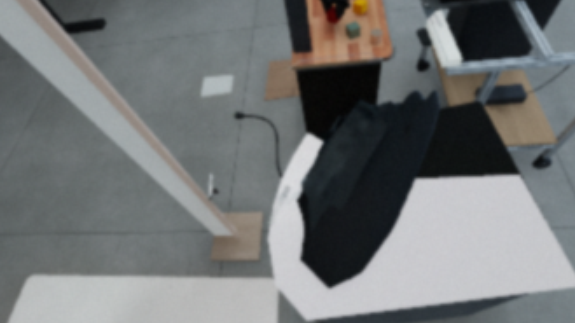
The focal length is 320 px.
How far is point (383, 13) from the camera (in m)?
0.898
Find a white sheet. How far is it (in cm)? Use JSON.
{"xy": [423, 264], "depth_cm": 59.0}
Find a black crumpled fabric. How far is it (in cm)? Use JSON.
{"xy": [366, 163], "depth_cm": 67.5}
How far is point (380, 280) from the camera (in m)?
0.589
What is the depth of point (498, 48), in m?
1.095
